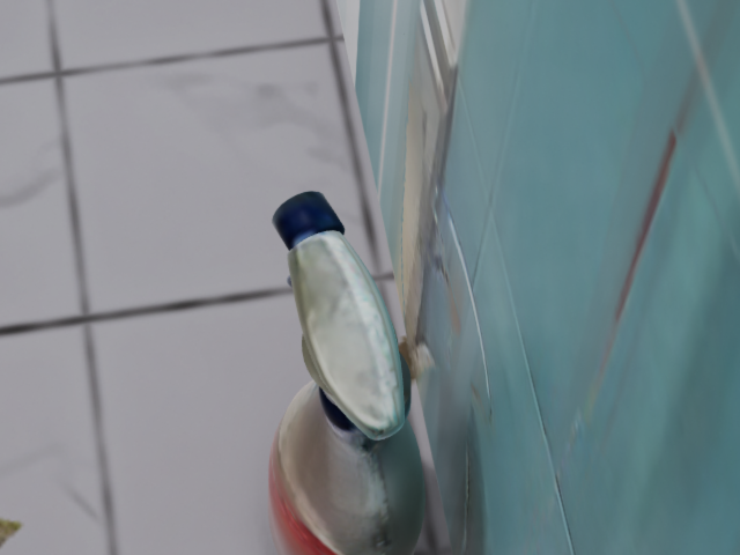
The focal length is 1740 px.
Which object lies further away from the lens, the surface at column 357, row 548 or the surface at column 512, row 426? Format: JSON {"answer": "surface at column 357, row 548"}
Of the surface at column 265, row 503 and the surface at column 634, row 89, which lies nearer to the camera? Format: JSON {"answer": "surface at column 634, row 89"}
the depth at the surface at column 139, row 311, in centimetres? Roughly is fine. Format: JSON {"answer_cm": 88}
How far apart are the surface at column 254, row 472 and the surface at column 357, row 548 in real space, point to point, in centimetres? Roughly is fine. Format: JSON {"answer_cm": 13}
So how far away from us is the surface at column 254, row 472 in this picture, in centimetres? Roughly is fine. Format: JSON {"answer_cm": 85}
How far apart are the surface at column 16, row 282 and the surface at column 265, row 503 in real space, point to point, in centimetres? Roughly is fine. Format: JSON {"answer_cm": 17}
